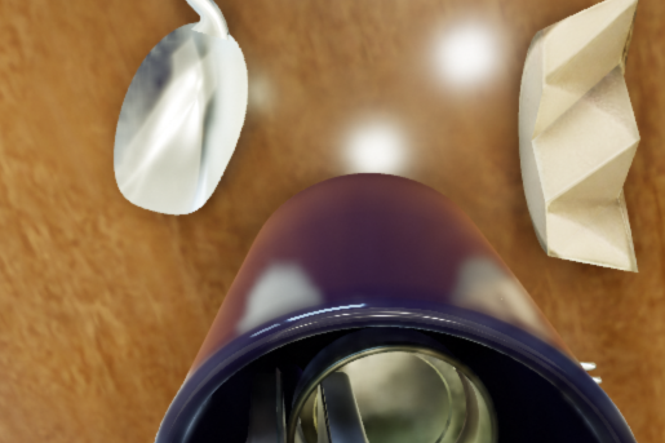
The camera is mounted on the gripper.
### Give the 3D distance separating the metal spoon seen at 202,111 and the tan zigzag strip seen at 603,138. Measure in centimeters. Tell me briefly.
Somewhere around 11.4 centimeters.

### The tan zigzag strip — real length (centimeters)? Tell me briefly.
Roughly 6.5 centimeters.

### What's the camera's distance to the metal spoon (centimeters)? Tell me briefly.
About 16.9 centimeters.

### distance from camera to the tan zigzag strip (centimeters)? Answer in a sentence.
The camera is 13.9 centimeters from the tan zigzag strip.

